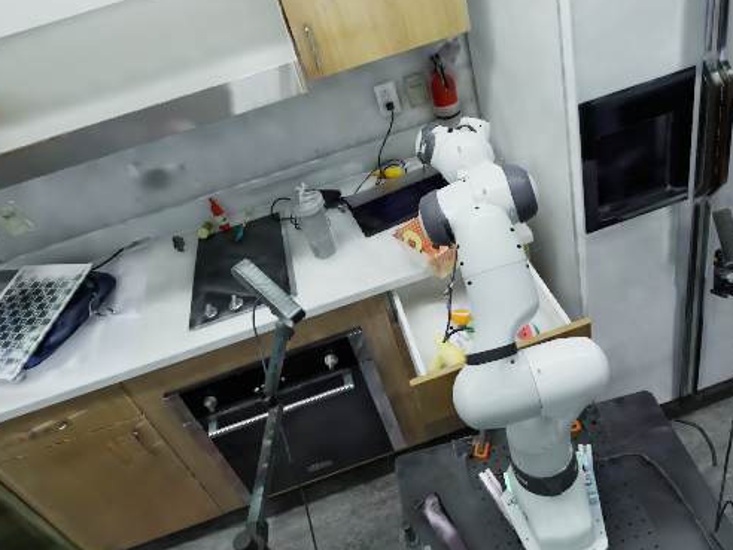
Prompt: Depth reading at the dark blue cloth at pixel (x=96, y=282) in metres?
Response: About 1.9m

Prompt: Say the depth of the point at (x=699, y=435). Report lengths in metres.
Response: About 2.0m

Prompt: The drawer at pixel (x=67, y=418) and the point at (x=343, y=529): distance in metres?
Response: About 1.0m

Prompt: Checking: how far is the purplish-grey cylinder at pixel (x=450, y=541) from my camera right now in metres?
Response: About 1.2m

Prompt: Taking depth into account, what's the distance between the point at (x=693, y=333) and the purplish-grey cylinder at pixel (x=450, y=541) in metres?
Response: About 1.1m

